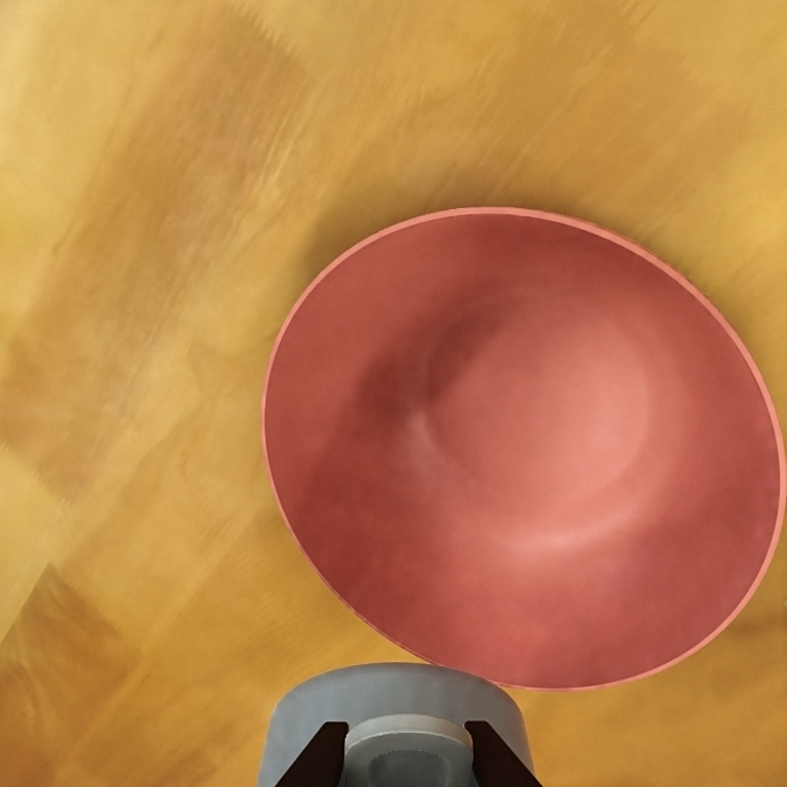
How far off are the gripper fingertips from the pinkish-red bowl at 534,406 in centimeters? Approx. 19.3 cm.
